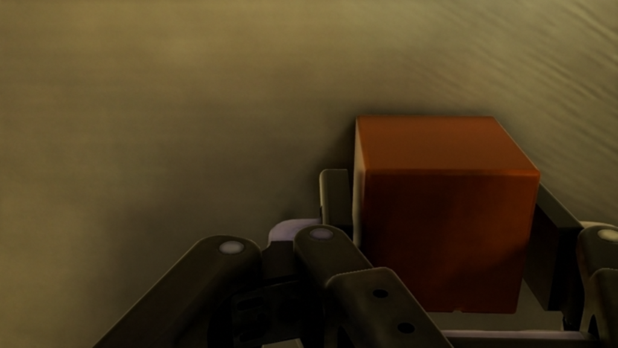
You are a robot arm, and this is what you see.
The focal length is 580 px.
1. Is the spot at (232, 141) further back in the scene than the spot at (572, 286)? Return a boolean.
True
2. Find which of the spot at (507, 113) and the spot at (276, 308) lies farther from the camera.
The spot at (507, 113)
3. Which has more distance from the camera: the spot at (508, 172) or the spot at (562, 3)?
The spot at (562, 3)
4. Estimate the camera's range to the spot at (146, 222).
Roughly 18 cm
